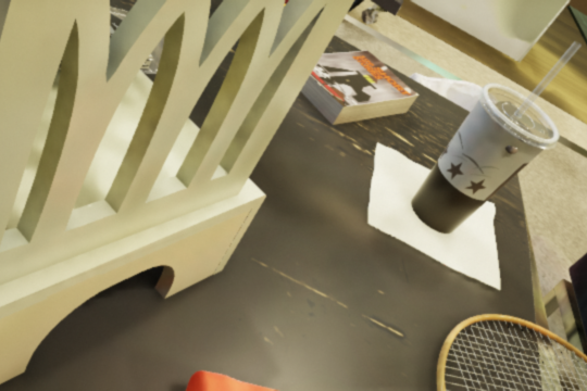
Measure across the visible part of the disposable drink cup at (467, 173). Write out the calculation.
Actual size ≈ 6.9 cm
Edge pixels: (441, 154), (494, 194)
Apparent size = √((494 − 441)² + (194 − 154)²) = 66 px
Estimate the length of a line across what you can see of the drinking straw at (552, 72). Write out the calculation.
Actual size ≈ 9.2 cm
Edge pixels: (516, 116), (578, 42)
Apparent size = √((578 − 516)² + (116 − 42)²) = 97 px
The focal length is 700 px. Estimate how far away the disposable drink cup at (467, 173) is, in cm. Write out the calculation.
Depth = focal length × actual size / apparent size = 700 × 6.9 / 66 = 73.2 cm
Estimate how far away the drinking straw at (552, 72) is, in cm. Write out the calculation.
Depth = focal length × actual size / apparent size = 700 × 9.2 / 97 = 66.4 cm
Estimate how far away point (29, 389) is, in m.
0.430
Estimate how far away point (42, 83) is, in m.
0.275
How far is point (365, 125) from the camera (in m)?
0.888
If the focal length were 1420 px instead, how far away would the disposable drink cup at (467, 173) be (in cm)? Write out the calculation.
Depth = focal length × actual size / apparent size = 1420 × 6.9 / 66 = 148.5 cm
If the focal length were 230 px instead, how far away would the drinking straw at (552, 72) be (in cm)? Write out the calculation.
Depth = focal length × actual size / apparent size = 230 × 9.2 / 97 = 21.8 cm
